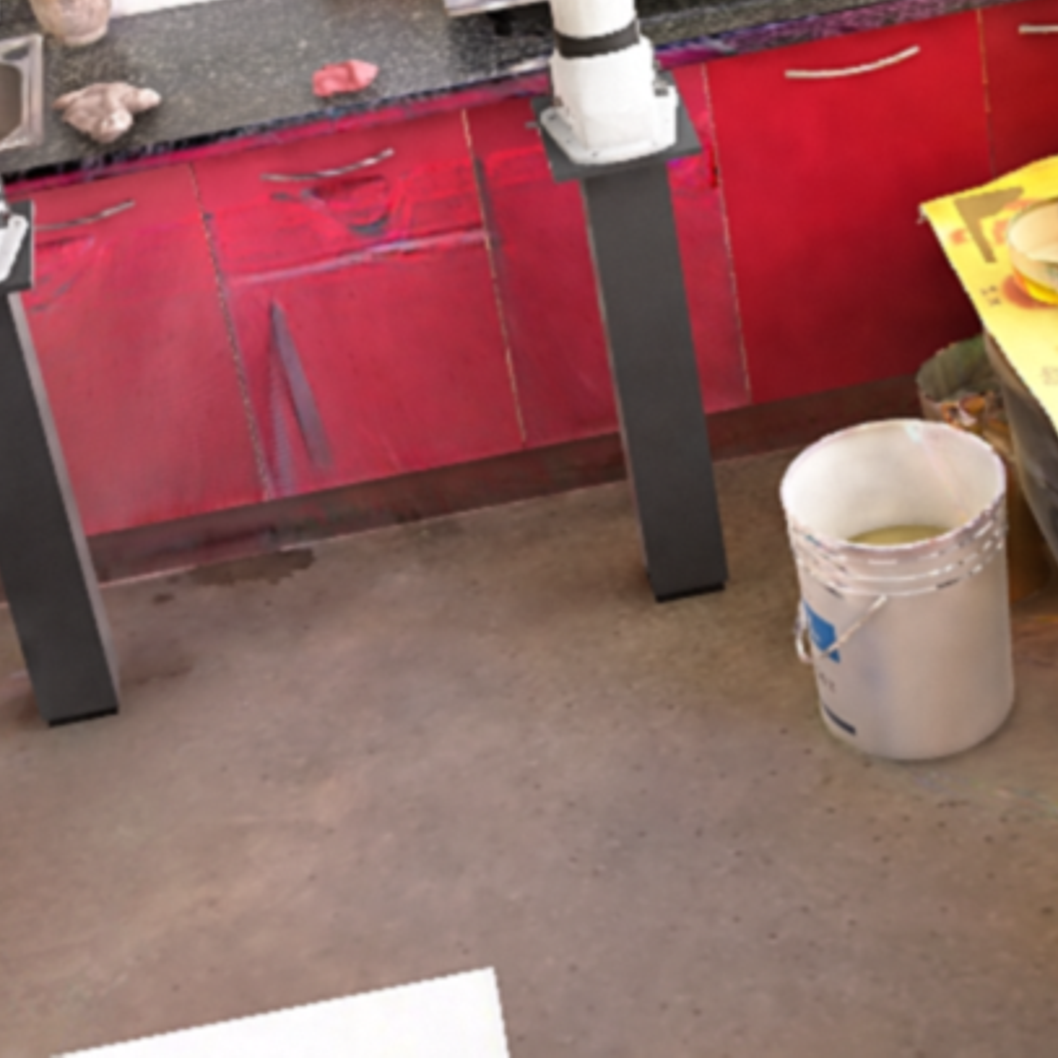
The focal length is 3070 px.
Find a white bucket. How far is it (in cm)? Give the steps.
Position in the image: (890, 679)
Opposite edges: (890, 421), (905, 758)
Span in pixels = √((905 − 890)² + (758 − 421)²) = 337 px
Actual span ≈ 44.9 cm
Depth = focal length × actual span ÷ span in pixels = 3070 × 44.9 ÷ 337 = 409.0 cm
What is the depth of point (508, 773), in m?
4.204
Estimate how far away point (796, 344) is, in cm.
467.6
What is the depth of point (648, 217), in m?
4.165
